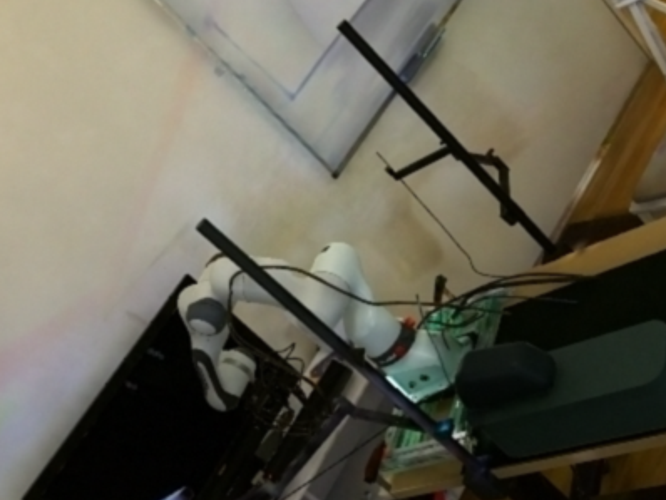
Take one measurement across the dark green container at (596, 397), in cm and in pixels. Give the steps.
True size ≈ 18.1 cm
Opposite edges: (573, 344), (597, 441)
Size in the image = √((597 - 573)² + (441 - 344)²) = 100 px
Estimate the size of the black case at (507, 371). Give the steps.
True size ≈ 19.4 cm
Opposite edges: (455, 385), (553, 359)
Size in the image = √((553 - 455)² + (385 - 359)²) = 101 px
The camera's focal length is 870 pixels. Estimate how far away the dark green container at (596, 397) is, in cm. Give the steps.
Distance = focal length × true size / size in the image = 870 × 18.1 / 100 = 157.5 cm
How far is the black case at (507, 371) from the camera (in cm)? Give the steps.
Distance = focal length × true size / size in the image = 870 × 19.4 / 101 = 167.1 cm
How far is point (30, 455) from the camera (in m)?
2.52
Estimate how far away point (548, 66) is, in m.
3.76
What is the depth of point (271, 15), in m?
3.06
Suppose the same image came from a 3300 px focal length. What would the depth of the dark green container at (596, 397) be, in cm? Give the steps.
Distance = focal length × true size / size in the image = 3300 × 18.1 / 100 = 597.3 cm
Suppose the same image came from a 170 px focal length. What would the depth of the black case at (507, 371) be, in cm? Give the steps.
Distance = focal length × true size / size in the image = 170 × 19.4 / 101 = 32.7 cm
